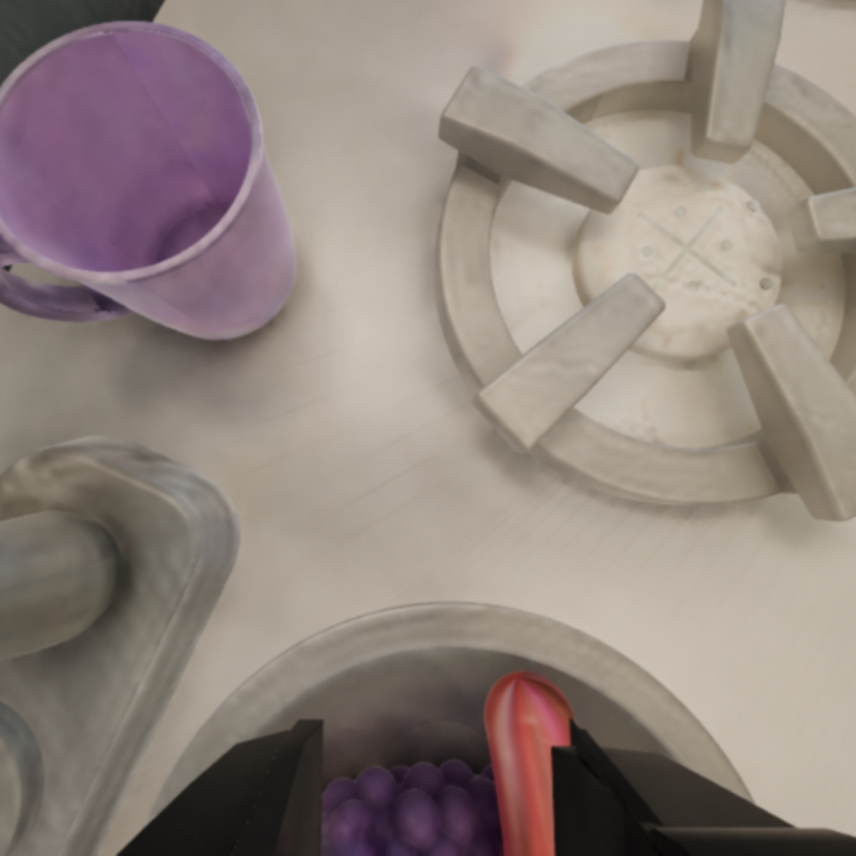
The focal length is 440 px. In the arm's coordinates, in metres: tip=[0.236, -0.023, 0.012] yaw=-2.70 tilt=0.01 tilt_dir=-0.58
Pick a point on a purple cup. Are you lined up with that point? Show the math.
Purple cup: at (93, 158)
Spot straight below the gripper: (422, 642)
Offset right in the image: about -0.076 m
Offset up in the image: about 0.119 m
Image right, in the arm's axes = (cos(yaw), sin(yaw)) = (cos(-2.70), sin(-2.70)) = (-0.904, -0.427)
Image up, in the arm's axes = (-sin(yaw), cos(yaw)) = (0.427, -0.904)
Move = offset right * image right + offset up * image up = -0.076 * (-0.904, -0.427) + 0.119 * (0.427, -0.904) = (0.120, -0.075) m
New position = tip + move = (0.236, -0.023) + (0.120, -0.075) = (0.356, -0.098) m
Length of the move = sqrt(0.120^2 + (-0.075)^2) = 0.142 m
Lined up (within 0.02 m)? 0.142 >= 0.02, so no
